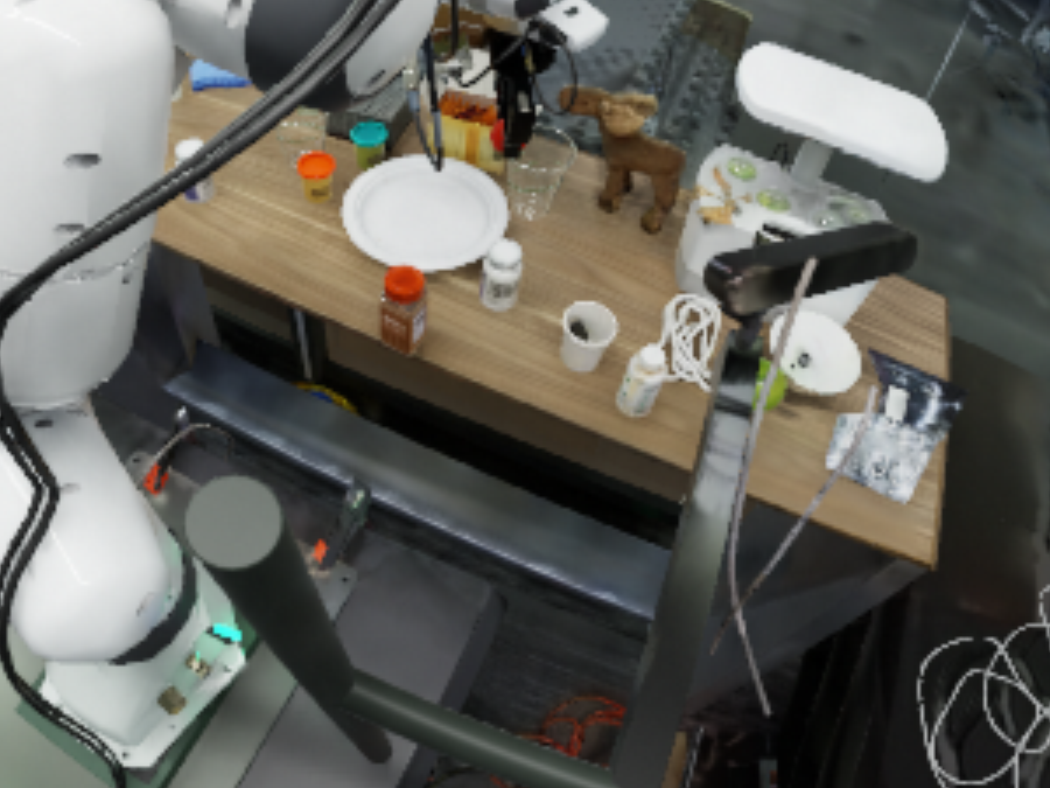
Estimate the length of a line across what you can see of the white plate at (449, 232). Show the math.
True size: about 21.7 cm
Edge pixels: (343, 211), (507, 211)
Size in the image = 507 - 343 = 164 px
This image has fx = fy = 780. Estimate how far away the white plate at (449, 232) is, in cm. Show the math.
Depth = focal length * true size / size in the image = 780 * 21.7 / 164 = 103.2 cm
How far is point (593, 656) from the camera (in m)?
1.70
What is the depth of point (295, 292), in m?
0.94
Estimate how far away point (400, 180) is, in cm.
107.7
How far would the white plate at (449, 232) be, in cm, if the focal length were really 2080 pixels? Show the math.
Depth = focal length * true size / size in the image = 2080 * 21.7 / 164 = 275.2 cm
